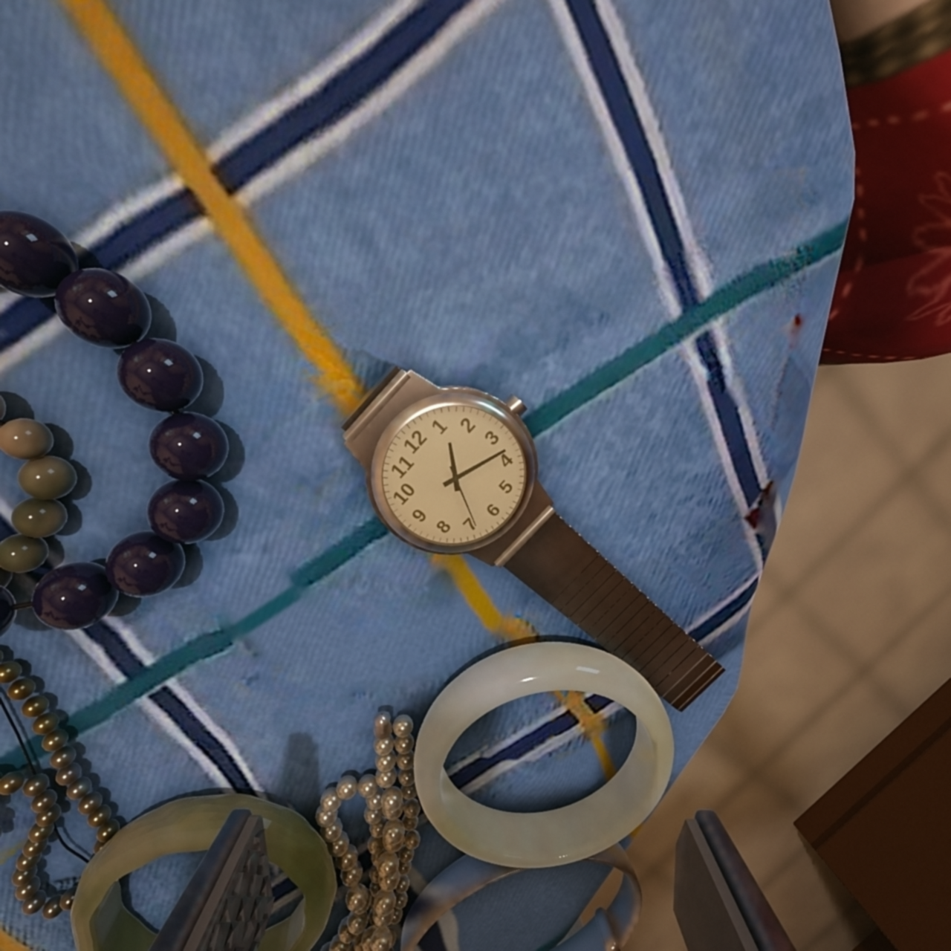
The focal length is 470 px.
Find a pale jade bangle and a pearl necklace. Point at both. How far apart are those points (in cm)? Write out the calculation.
Pale jade bangle: at (654, 752), depth ≈ 12.6 cm
Pearl necklace: at (385, 911), depth ≈ 13.4 cm
Offset in the image plane ≈ 8.9 cm
Depth offset = 13.4 - 12.6 = 0.8 cm
Straight-line distance = √(offset in the image plane² + depth offset²) = √(8.9² + 0.8²) = 8.9 cm
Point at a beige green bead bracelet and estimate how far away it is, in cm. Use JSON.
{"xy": [28, 440], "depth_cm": 9.3}
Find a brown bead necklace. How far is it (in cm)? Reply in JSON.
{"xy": [26, 869], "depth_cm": 12.1}
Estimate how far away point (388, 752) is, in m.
0.126
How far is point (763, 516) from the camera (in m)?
0.134
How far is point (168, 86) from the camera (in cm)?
9.0
